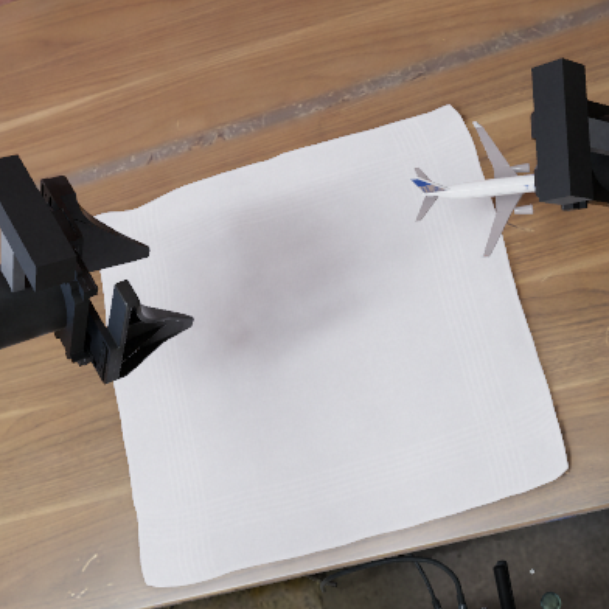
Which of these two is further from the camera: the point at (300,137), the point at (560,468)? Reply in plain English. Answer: Seen from the camera, of the point at (300,137) and the point at (560,468) the further one is the point at (300,137).
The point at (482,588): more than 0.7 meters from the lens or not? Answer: yes
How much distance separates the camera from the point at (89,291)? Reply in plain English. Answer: The camera sees the point at (89,291) at a depth of 0.610 meters.
